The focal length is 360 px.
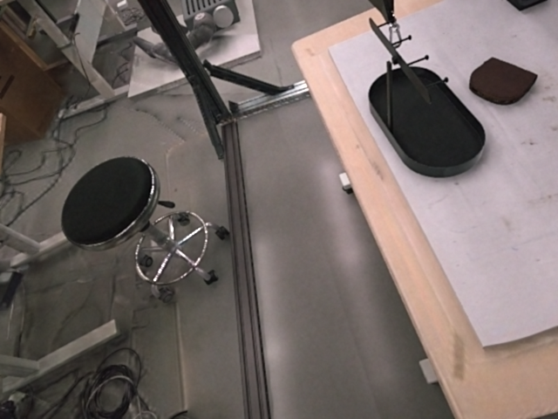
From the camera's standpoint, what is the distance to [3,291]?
167.8cm

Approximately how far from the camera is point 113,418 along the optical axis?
4.127 ft

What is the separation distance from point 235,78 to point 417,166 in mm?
1254

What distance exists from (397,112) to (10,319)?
6.055 feet

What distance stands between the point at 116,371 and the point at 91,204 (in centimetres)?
66.4

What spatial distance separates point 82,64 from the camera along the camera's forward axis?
2.007 meters

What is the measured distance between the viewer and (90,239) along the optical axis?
103.6cm

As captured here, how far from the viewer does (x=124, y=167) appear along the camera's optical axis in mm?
1142

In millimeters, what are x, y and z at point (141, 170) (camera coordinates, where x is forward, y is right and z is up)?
(1116, -421, 119)

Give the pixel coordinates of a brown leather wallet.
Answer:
(509, 79)

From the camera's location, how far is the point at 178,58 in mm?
1577

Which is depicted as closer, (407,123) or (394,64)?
(394,64)

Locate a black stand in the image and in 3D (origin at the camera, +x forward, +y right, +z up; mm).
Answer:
(422, 140), at (730, 288, 137)

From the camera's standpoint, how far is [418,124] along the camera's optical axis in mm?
754

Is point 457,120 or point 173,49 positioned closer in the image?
point 457,120

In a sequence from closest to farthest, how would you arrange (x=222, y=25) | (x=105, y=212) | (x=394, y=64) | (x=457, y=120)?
(x=394, y=64) < (x=457, y=120) < (x=105, y=212) < (x=222, y=25)

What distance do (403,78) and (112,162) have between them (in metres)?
0.897

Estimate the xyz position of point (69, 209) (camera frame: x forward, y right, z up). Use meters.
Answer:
(1.114, -0.643, -0.001)

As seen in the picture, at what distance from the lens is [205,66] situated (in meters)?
1.650
